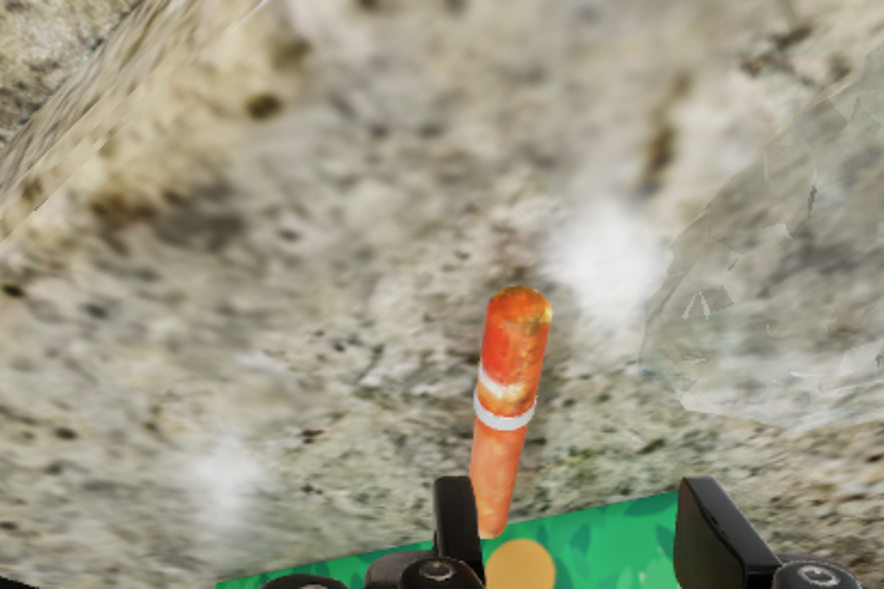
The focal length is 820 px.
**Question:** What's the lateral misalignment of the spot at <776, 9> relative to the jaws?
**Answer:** right: 44 mm

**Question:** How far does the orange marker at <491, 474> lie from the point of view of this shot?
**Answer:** about 280 mm

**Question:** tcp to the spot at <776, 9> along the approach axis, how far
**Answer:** about 29 mm

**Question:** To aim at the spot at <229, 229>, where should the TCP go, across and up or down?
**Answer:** left: 79 mm; up: 53 mm

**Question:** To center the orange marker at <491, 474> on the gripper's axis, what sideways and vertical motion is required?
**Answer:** left: 5 mm; down: 35 mm

